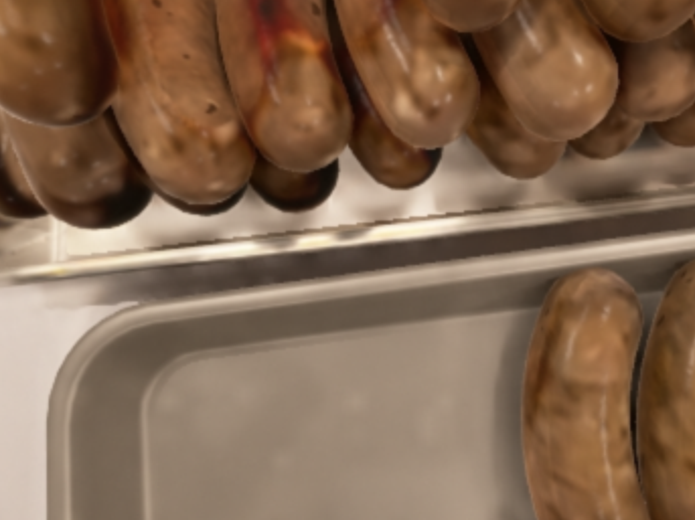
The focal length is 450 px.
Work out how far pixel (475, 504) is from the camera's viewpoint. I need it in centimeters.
15.1 centimeters
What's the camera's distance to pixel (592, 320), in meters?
0.123 meters
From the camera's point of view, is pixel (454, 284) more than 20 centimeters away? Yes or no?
no
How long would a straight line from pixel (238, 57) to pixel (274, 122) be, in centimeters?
2.3 centimeters
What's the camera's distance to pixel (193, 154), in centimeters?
13.5 centimeters
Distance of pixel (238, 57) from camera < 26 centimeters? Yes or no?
yes
